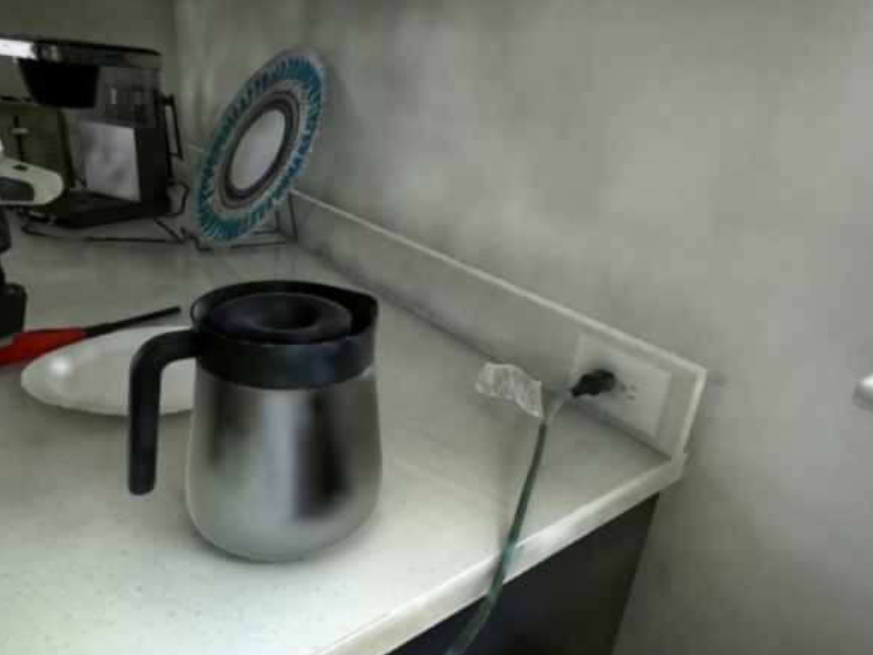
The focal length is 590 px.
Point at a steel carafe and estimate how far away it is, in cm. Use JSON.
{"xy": [306, 407], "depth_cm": 40.1}
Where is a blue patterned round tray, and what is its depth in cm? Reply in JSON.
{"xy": [241, 146], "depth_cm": 120.7}
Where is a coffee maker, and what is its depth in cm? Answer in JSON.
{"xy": [106, 86], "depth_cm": 121.6}
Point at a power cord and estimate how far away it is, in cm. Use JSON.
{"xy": [601, 378], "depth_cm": 66.0}
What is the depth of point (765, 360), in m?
0.571
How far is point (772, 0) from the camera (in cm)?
51.6
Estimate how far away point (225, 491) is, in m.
0.416
